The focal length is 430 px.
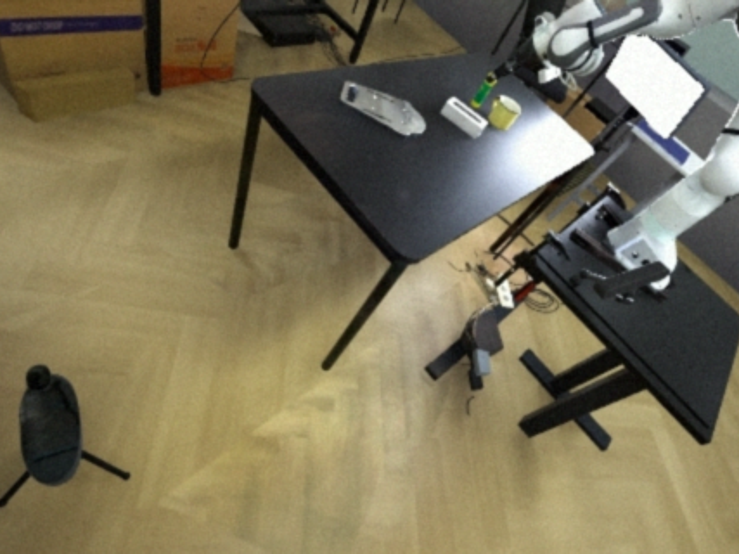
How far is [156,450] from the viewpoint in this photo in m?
1.273

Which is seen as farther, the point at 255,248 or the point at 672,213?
the point at 255,248

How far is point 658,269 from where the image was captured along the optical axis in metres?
0.881

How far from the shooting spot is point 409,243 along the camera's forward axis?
1.064 meters

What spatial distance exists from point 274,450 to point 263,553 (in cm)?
27.5

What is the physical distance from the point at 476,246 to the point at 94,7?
6.332 feet

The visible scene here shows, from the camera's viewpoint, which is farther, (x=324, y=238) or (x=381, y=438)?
(x=324, y=238)

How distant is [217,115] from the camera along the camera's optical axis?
2.128 meters

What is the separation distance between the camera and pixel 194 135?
78.70 inches

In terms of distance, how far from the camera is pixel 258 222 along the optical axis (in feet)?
6.126

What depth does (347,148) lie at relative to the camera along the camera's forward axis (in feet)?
3.881

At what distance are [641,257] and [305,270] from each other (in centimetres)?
122.0

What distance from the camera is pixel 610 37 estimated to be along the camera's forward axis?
101.3 centimetres

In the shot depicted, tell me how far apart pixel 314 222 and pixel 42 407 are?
1302 millimetres

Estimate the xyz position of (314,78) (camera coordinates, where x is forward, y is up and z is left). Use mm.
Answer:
(1310, 602, 166)

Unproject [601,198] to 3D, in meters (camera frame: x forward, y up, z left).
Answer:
(1.502, 0.283, -0.835)

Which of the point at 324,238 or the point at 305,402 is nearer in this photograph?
the point at 305,402
